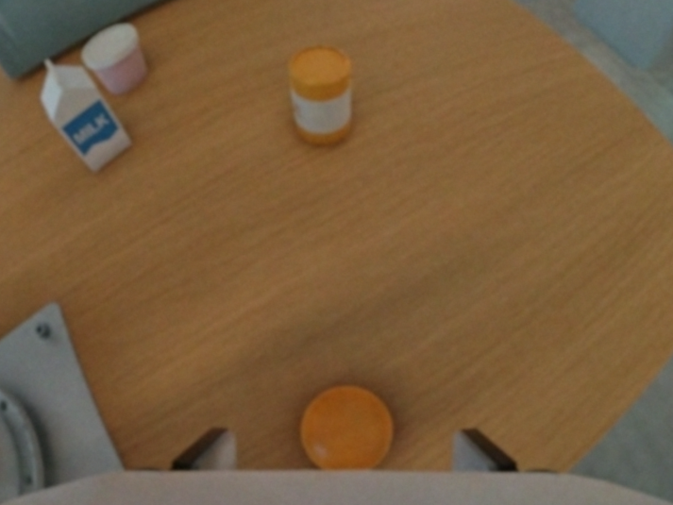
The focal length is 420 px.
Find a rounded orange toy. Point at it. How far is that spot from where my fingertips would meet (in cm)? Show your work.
Where the fingertips would meet: at (344, 465), depth ≈ 14.0 cm
Rounded orange toy: at (352, 438), depth ≈ 19.5 cm
Forward = object depth − fingertip depth = 19.5 − 14.0 = 5.5 cm
Right of the fingertips ≈ 0.6 cm
Down from the fingertips ≈ 1.2 cm
Total distance = √(forward² + right² + down²) = √(5.5² + 0.6² + 1.2²) = 5.7 cm
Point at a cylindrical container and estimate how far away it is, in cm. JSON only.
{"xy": [311, 107], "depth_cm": 27.2}
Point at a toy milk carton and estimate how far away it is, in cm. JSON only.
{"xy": [63, 85], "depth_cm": 23.8}
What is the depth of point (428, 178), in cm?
30.0
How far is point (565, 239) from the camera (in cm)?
28.0
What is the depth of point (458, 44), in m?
0.356
